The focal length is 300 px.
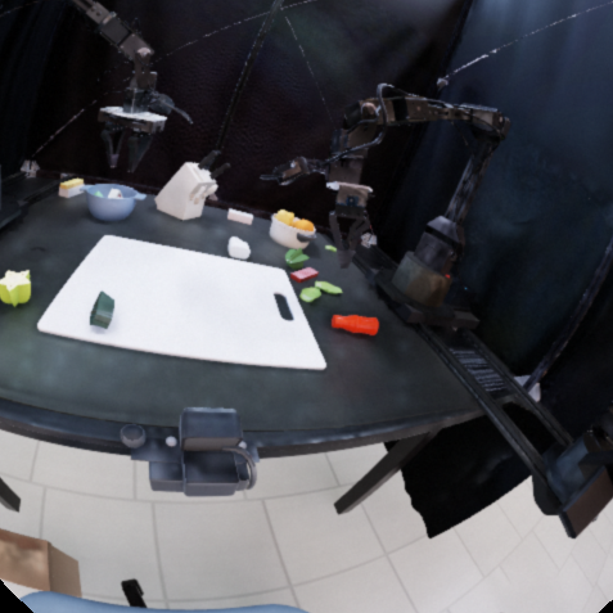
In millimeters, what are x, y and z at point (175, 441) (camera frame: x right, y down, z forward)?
(-110, 115, 216)

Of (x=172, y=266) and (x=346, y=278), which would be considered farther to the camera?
(x=346, y=278)

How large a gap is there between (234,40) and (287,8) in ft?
0.61

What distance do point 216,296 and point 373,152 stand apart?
0.76 m

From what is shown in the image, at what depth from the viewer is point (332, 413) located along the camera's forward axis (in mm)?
315

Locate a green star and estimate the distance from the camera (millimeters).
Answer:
[16, 282], 225 millimeters

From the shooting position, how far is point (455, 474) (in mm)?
628

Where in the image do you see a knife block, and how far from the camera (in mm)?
(189, 179), 584 mm

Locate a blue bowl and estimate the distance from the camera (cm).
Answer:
(98, 206), 46.1 cm

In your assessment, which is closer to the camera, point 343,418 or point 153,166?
point 343,418

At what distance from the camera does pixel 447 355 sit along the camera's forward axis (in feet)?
1.62

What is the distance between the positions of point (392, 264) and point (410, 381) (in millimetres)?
565

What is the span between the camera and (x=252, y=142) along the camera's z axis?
754mm

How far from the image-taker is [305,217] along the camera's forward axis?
94.9 cm

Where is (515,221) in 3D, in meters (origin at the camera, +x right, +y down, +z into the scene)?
(0.556, -0.218, 0.624)

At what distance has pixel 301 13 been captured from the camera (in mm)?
545

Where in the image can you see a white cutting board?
[219,310]

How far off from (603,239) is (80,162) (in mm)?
1297

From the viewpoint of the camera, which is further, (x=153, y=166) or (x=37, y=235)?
(x=153, y=166)

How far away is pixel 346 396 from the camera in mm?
347

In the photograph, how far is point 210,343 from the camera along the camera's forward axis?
0.33 m
